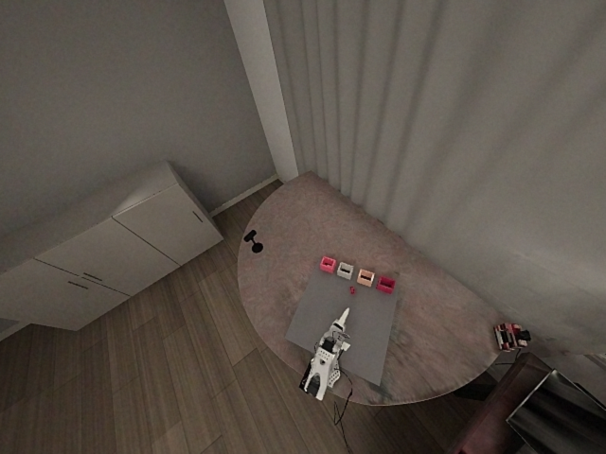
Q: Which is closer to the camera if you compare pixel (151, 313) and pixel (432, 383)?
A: Pixel (432, 383).
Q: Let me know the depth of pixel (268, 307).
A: 95 cm.
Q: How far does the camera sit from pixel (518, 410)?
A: 58 cm.
